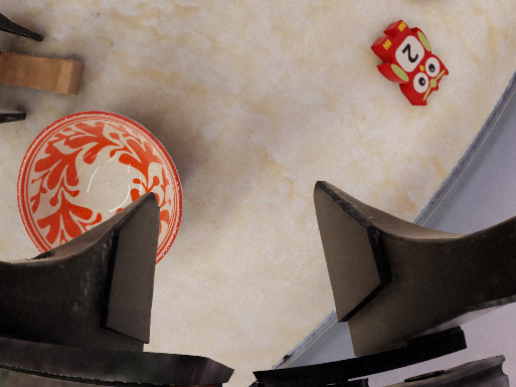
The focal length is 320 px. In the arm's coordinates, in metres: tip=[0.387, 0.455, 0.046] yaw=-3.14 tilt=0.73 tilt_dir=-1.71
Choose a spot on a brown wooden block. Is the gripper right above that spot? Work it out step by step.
Brown wooden block: pixel (14, 68)
Going straight down, the gripper lands at: (217, 150)
Gap right in the image: about -0.159 m
Gap up in the image: about 0.088 m
Image right, in the arm's axes = (cos(yaw), sin(yaw)) = (cos(-3.14), sin(-3.14)) = (-1.000, -0.002)
Image up, in the arm's axes = (-sin(yaw), cos(yaw)) = (0.002, -1.000)
Move = gap right * image right + gap up * image up = -0.159 * (-1.000, -0.002) + 0.088 * (0.002, -1.000) = (0.159, -0.088) m
Goal = tip + move = (0.387, 0.455) + (0.159, -0.088) = (0.546, 0.367) m
Distance to move = sqrt(0.159^2 + (-0.088)^2) = 0.182 m
Lined up (within 0.02 m)? 0.182 >= 0.02, so no
